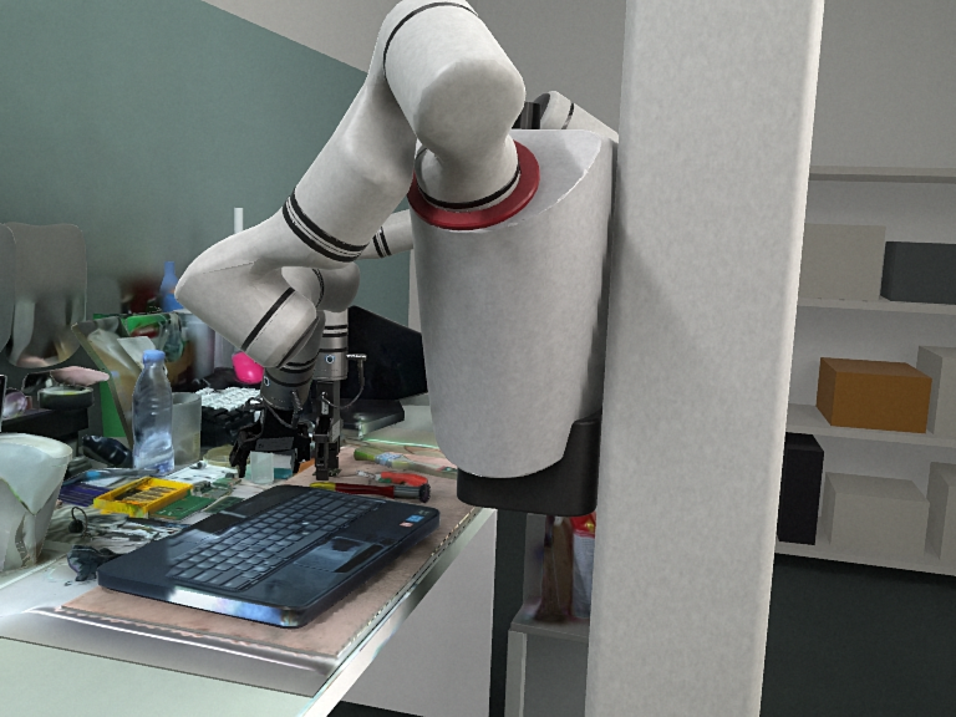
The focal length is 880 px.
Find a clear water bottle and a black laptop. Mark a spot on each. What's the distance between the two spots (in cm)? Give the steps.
Clear water bottle: at (146, 406), depth ≈ 130.0 cm
Black laptop: at (230, 568), depth ≈ 92.8 cm
Gap in the image plane ≈ 27.4 cm
Depth gap = 130.0 - 92.8 = 37.2 cm
Total distance = √(gap in the image plane² + depth gap²) = √(27.4² + 37.2²) = 46.2 cm
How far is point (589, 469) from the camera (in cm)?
79.7
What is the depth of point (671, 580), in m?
0.774
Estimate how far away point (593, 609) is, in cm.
80.2
